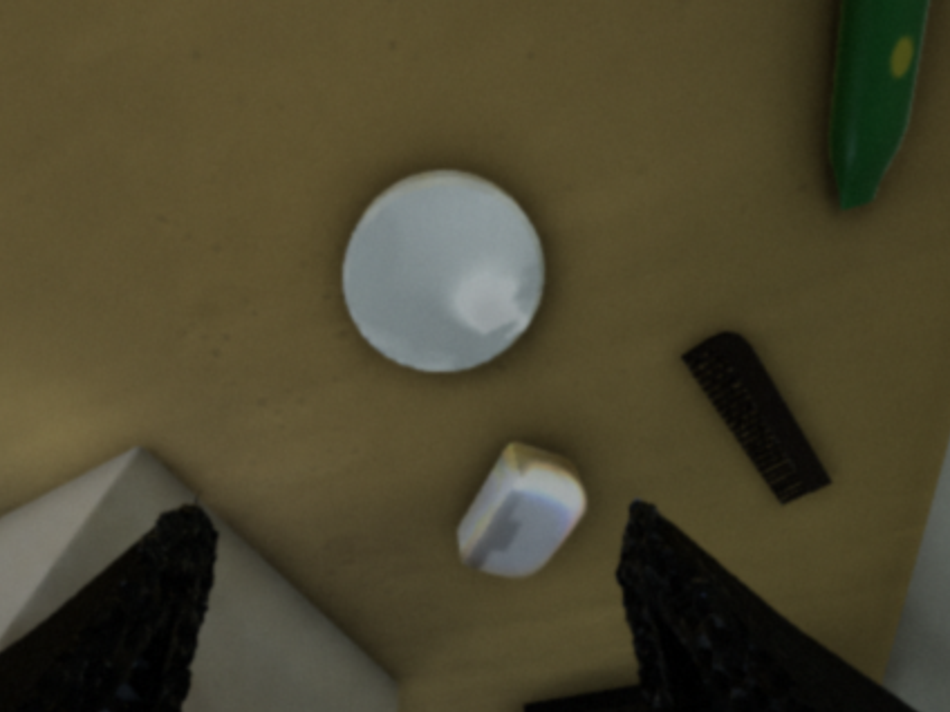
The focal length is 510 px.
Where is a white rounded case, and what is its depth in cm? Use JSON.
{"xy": [514, 540], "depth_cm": 21.2}
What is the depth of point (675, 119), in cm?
15.0
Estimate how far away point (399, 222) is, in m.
0.151
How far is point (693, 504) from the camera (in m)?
0.235
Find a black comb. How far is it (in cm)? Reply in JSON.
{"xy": [776, 417], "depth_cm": 20.3}
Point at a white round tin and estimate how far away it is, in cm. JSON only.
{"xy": [433, 278], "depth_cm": 16.0}
